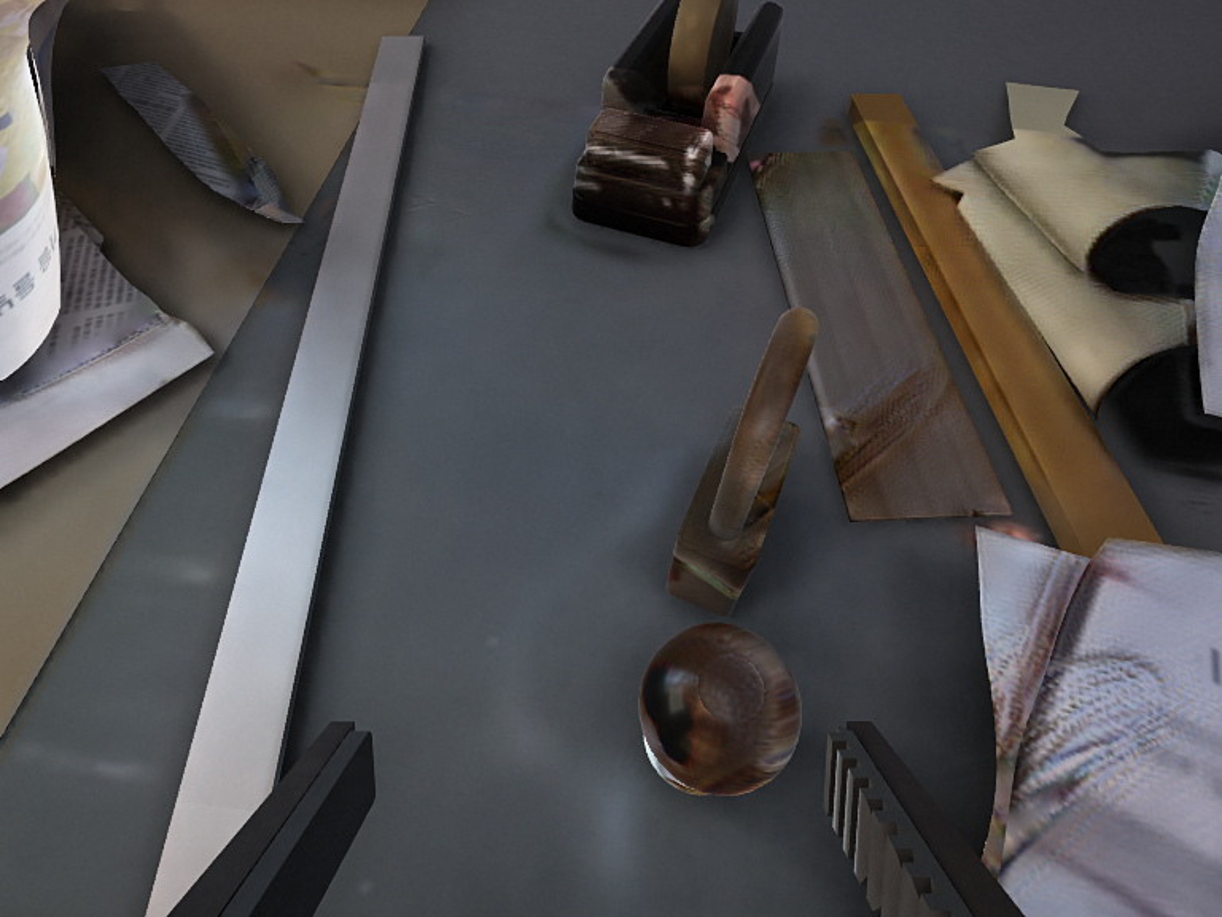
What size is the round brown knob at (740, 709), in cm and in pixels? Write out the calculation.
Actual size ≈ 3.5 cm
Edge pixels: (639, 709), (801, 709)
Size in pixels = 801 − 639 = 162 px
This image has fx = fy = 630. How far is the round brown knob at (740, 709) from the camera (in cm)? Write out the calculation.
Depth = focal length × actual size / size in pixels = 630 × 3.5 / 162 = 13.6 cm
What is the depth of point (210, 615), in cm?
19.6
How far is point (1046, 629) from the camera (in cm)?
16.3
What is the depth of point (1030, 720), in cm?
13.6
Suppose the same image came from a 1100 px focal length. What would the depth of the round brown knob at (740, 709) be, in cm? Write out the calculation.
Depth = focal length × actual size / size in pixels = 1100 × 3.5 / 162 = 23.8 cm
